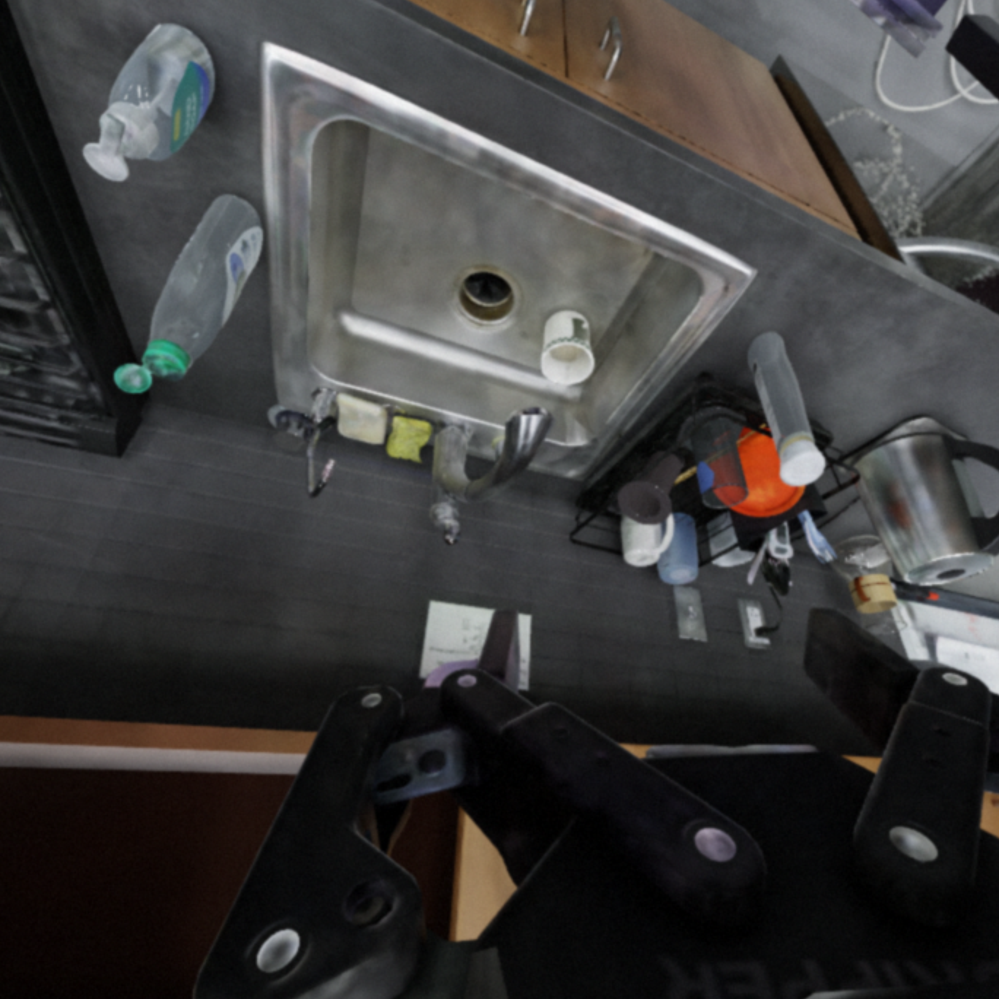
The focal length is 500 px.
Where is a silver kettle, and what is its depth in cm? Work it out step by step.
Location: (904, 503)
Edges: (924, 430), (983, 570)
Span in pixels = √((983 - 924)² + (570 - 430)²) = 152 px
True span ≈ 23.9 cm
Distance from the camera = focal length × true span / span in pixels = 500 × 23.9 / 152 = 78.6 cm
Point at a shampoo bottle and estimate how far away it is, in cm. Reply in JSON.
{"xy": [782, 408], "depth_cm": 62.4}
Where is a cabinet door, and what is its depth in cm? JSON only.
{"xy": [608, 57], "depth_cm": 65.3}
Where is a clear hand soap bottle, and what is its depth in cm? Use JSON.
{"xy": [145, 81], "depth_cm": 37.2}
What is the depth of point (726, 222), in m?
0.562
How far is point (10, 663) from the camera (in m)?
0.596
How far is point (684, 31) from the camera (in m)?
0.883
